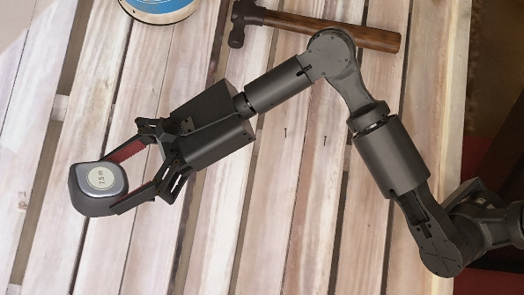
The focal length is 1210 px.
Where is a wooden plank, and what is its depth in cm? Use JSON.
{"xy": [12, 178], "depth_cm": 191.9}
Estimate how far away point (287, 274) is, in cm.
185.5
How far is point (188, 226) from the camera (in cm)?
200.3
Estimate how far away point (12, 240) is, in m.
1.871
